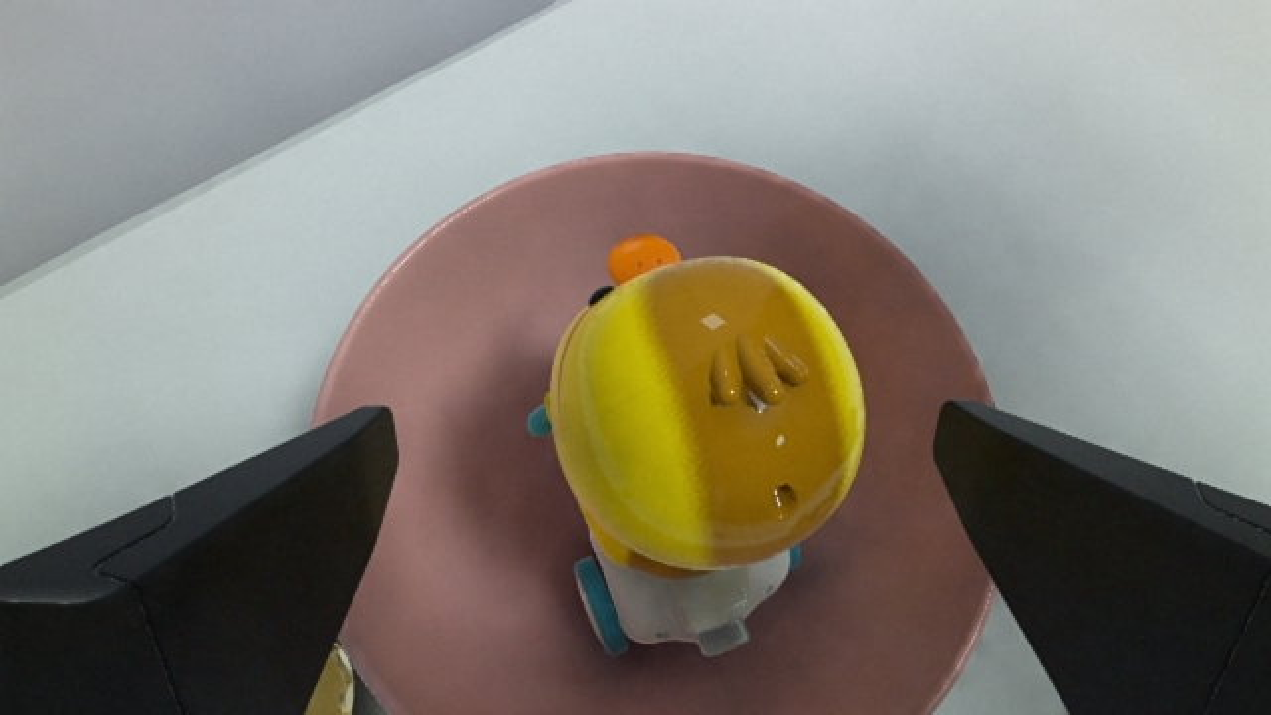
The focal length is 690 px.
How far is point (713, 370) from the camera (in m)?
0.09
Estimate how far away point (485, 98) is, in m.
0.28
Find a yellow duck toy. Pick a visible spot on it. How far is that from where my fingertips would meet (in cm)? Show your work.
Where the fingertips would meet: at (669, 434), depth ≈ 11.0 cm
Yellow duck toy: at (688, 487), depth ≈ 9.3 cm
Ahead = object depth − fingertip depth = 9.3 − 11.0 = -1.7 cm
Right of the fingertips ≈ 0.2 cm
Down from the fingertips ≈ 0.5 cm
Straight-line distance = √(ahead² + right² + down²) = √((-1.7)² + 0.2² + 0.5²) = 1.8 cm
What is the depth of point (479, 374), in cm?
20.0
